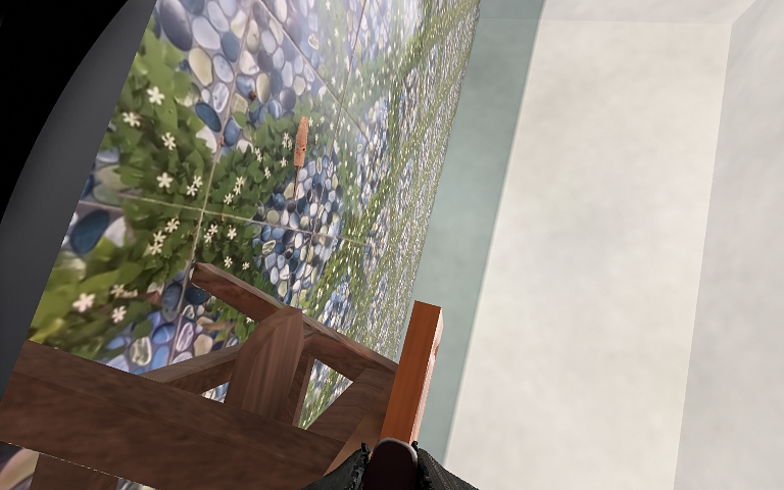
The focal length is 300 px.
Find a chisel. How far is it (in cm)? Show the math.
Location: (303, 135)
Opposite edges: (294, 198), (304, 116)
Span in the image = sqrt((304 - 294)^2 + (198 - 116)^2) = 83 px
Actual span: about 19.6 cm
Depth = focal length * actual span / span in the image = 300 * 19.6 / 83 = 70.8 cm
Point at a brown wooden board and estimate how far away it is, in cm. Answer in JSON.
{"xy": [406, 412], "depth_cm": 20.6}
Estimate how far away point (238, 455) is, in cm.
16.7
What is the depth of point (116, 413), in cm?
16.5
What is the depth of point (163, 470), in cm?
16.5
